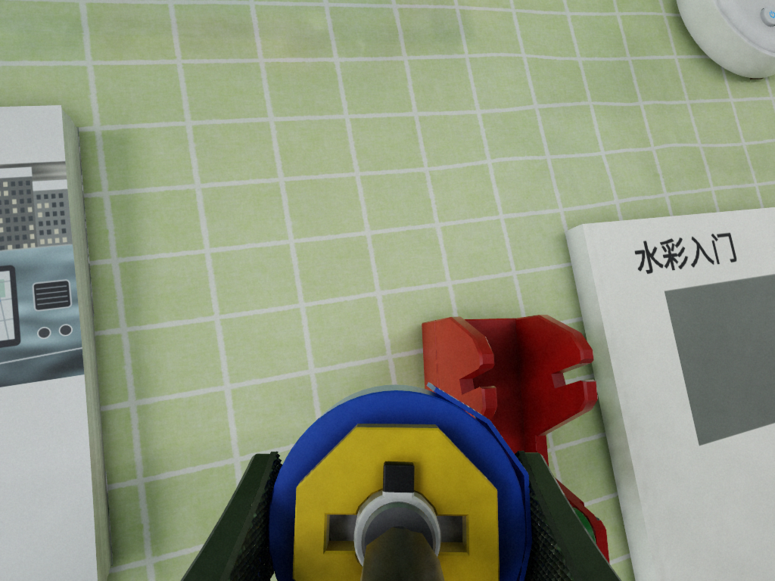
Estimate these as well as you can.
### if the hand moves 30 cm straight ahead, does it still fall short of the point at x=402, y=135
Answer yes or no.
No

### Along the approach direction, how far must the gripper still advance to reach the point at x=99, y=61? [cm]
21.0

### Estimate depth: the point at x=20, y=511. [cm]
18.6

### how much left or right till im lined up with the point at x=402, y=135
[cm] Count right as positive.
0.7

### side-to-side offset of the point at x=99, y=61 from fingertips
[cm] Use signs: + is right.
-16.8

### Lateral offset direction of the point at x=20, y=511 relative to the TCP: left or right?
left

